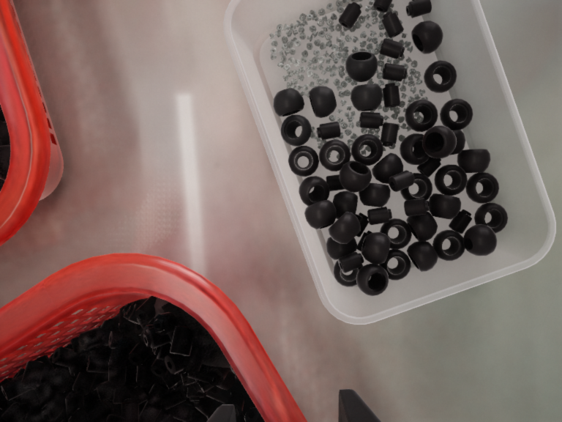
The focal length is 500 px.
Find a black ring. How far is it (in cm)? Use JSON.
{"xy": [450, 74], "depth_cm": 28.1}
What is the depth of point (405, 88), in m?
0.29
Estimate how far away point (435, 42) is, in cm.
27.5
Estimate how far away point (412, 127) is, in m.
0.28
